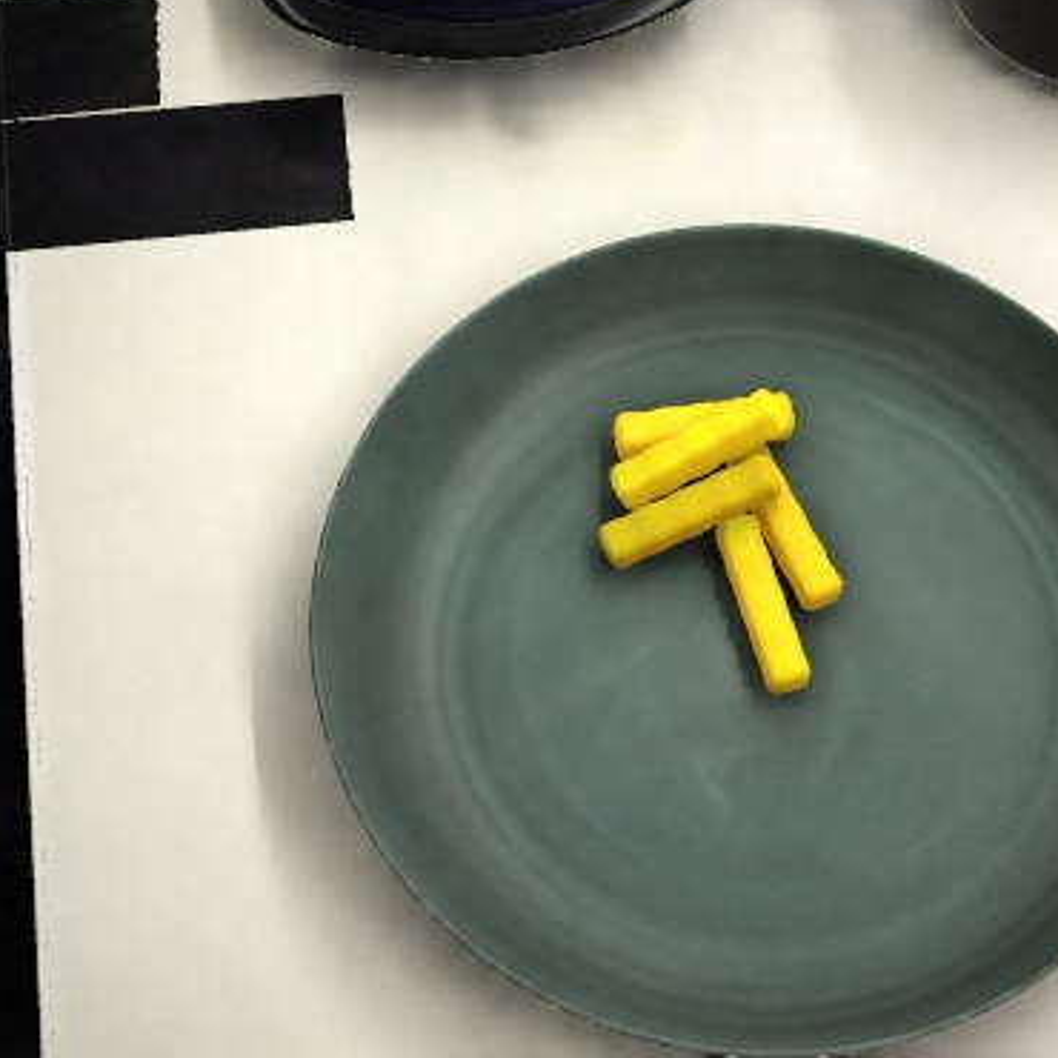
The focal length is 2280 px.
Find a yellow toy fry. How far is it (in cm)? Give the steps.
Position in the image: (750, 581)
Edge pixels: (733, 518), (792, 689)
Apparent size = √((792 - 733)² + (689 - 518)²) = 181 px
Actual size ≈ 5.4 cm
Distance = focal length · actual size / apparent size = 2280 · 5.4 / 181 = 68.0 cm
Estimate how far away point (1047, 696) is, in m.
0.65
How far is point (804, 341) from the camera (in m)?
0.70
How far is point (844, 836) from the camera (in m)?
0.63
